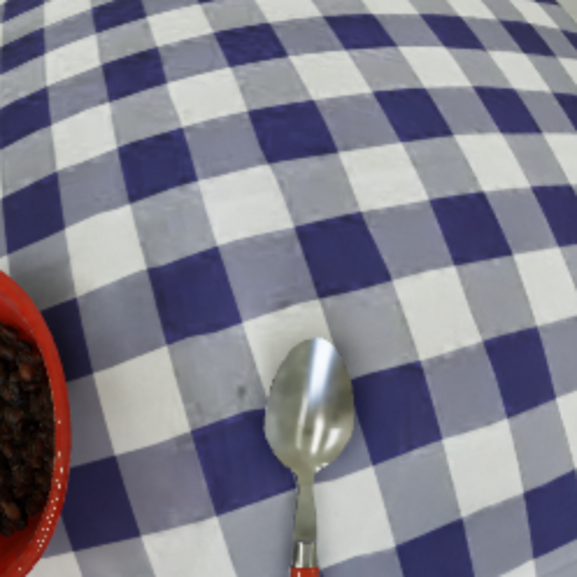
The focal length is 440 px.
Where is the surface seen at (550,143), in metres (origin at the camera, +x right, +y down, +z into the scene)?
(0.187, -0.119, 0.274)

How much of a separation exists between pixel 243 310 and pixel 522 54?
321 mm

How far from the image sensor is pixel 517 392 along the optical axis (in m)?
0.214

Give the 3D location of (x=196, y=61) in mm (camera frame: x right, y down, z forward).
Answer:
(-59, -160, 272)

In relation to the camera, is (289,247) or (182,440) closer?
(182,440)

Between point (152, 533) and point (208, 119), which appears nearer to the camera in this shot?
point (152, 533)

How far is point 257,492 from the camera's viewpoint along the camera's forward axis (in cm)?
19.0

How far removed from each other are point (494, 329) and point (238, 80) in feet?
0.712

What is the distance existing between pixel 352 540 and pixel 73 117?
305mm

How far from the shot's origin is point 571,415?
21.2 centimetres

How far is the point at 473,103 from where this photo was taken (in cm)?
27.6

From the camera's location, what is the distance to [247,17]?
0.953 ft

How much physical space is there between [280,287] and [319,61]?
0.554ft

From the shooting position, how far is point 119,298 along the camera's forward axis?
217 mm

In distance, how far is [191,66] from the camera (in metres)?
0.271

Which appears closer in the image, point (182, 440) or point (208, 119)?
point (182, 440)

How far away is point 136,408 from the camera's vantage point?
200 millimetres
